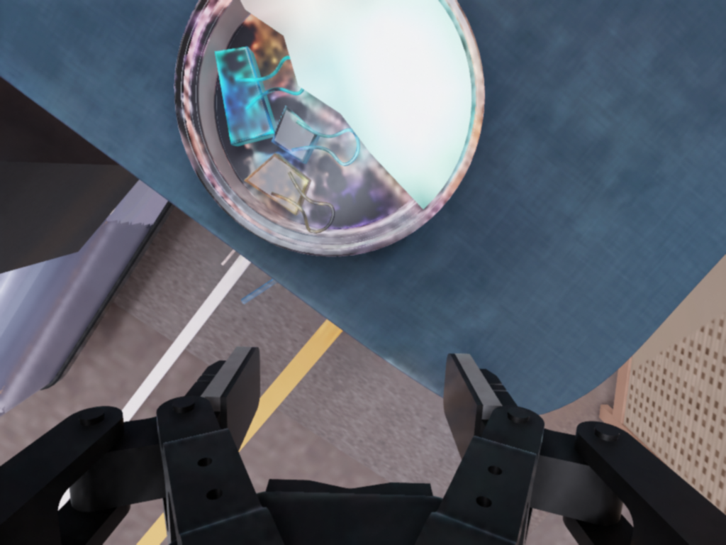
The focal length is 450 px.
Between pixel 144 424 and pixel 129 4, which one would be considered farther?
pixel 129 4

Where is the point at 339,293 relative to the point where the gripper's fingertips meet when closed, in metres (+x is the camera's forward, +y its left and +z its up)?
(0.061, 0.008, 0.026)

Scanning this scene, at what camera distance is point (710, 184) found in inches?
8.03

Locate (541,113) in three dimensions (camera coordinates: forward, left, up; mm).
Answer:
(197, -78, 69)

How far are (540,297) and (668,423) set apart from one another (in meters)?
0.79

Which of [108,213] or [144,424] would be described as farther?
[108,213]

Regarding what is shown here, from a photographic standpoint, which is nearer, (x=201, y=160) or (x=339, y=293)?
(x=201, y=160)

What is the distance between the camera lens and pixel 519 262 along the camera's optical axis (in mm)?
211

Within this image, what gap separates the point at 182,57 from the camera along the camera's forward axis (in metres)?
0.14

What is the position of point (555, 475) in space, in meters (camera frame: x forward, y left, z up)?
(0.102, -0.044, -0.046)

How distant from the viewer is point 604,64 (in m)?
0.19

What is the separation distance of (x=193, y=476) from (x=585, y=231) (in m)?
0.19

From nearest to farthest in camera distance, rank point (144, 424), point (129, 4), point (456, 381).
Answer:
point (144, 424) → point (456, 381) → point (129, 4)

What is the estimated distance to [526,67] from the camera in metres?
0.19

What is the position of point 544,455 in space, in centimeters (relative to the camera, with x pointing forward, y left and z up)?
(10.2, -4.1, -4.1)

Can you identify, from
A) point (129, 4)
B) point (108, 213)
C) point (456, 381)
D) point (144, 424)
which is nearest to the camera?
point (144, 424)

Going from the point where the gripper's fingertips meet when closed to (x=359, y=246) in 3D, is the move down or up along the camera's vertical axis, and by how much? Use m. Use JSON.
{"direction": "up", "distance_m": 0.045}

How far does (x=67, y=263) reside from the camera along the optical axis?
23.03 inches

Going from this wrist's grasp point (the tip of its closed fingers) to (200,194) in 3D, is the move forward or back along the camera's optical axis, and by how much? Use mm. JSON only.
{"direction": "forward", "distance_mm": 51}

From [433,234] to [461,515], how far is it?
0.15 m

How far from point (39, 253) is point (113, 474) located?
0.46 meters

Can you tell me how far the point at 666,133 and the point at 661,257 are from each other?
0.06 meters

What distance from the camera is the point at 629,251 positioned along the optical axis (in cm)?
21.0

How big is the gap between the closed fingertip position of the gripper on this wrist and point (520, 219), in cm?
11.1

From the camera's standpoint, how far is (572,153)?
0.20m

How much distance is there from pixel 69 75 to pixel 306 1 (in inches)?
4.61

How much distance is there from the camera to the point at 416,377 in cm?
22.3
